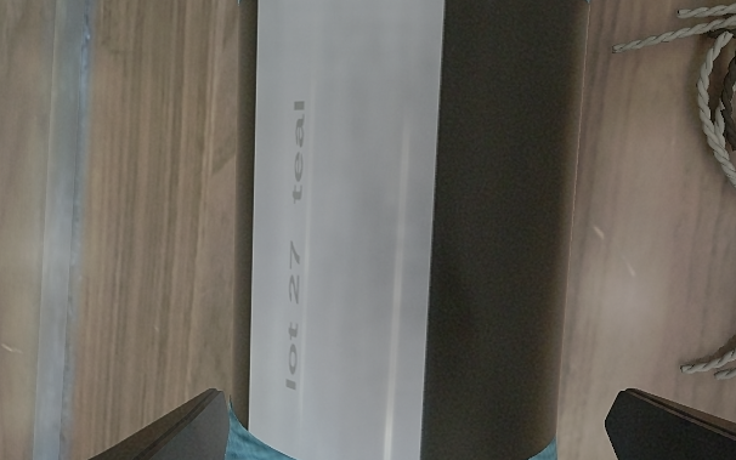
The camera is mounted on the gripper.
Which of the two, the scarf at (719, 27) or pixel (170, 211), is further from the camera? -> Pixel (170, 211).
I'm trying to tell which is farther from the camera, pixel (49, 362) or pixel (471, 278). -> Pixel (49, 362).
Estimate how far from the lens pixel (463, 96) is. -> ~12.8 cm.
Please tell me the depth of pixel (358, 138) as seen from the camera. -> ~12.9 cm.
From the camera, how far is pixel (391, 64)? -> ~12.6 cm.
